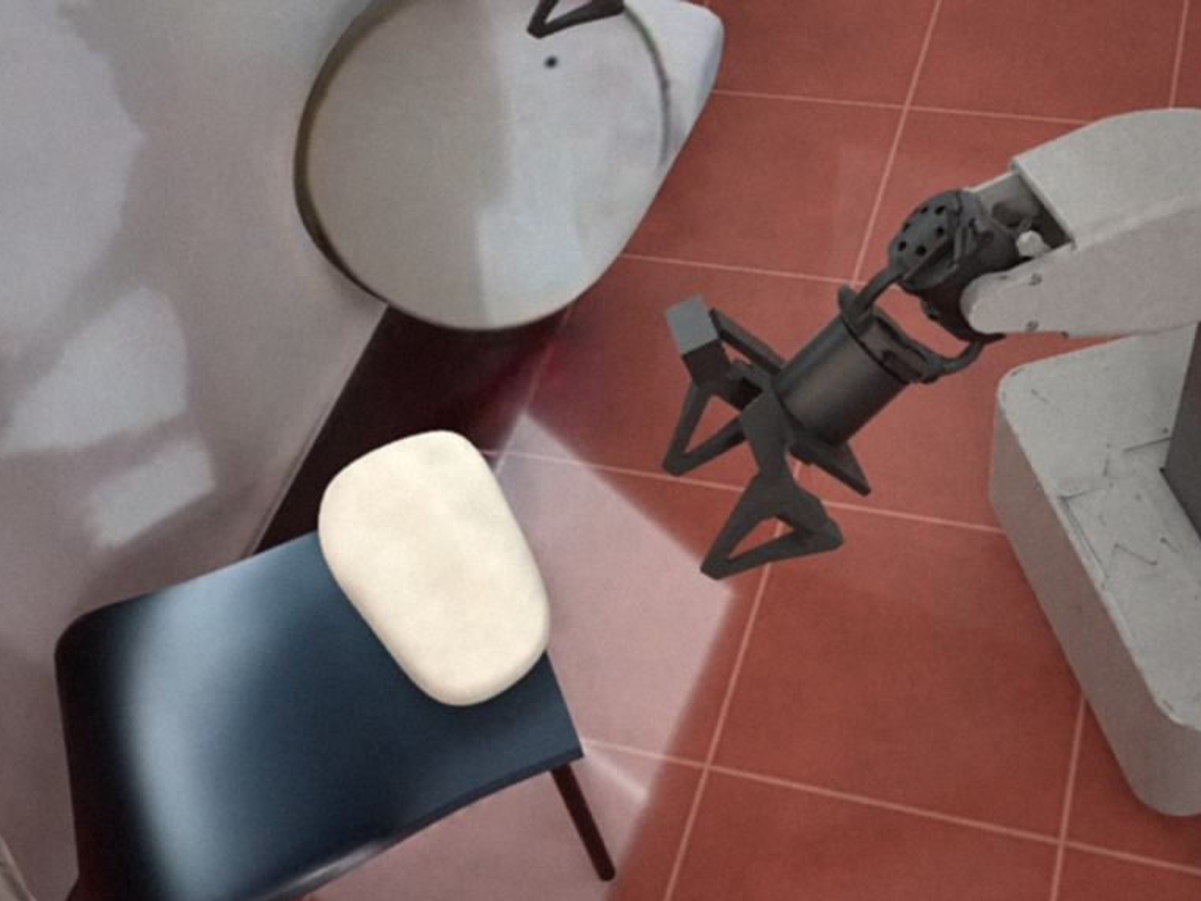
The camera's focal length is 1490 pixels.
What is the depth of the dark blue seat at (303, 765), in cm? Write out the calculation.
Physical size ≈ 47.3 cm
Opposite edges: (75, 847), (555, 676)
Size in pixels = √((555 − 75)² + (847 − 676)²) = 510 px
Distance from the camera = focal length × physical size / size in pixels = 1490 × 47.3 / 510 = 138.2 cm
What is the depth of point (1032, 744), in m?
1.709
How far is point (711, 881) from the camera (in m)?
1.660
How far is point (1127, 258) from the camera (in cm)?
77.2
